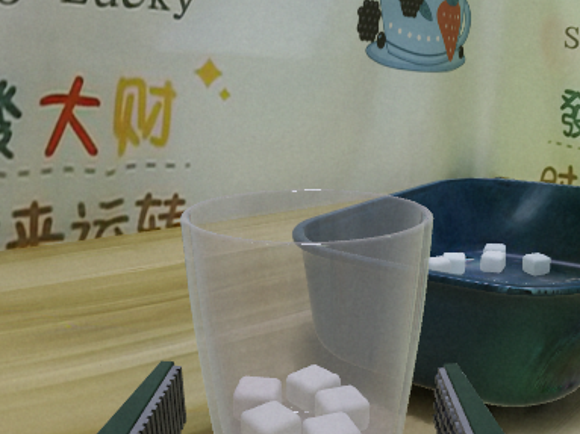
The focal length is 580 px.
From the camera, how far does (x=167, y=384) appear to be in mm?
177

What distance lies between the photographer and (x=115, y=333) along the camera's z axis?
314mm

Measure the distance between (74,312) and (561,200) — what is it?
349 millimetres

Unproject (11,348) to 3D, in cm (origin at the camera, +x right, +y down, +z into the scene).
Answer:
(-15.2, 7.3, 28.6)

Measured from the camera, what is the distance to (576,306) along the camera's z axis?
0.653 ft

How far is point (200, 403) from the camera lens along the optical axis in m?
0.244

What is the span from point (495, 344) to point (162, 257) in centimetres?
30.9

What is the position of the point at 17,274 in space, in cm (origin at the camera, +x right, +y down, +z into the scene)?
(-20.7, 4.7, 40.8)

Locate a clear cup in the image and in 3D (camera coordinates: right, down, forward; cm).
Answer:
(329, 260), at (1.0, 1.1, 14.8)

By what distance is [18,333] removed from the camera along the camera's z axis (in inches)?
12.05

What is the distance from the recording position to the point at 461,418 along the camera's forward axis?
151 millimetres

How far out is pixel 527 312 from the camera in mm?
201

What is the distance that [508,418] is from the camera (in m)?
0.221
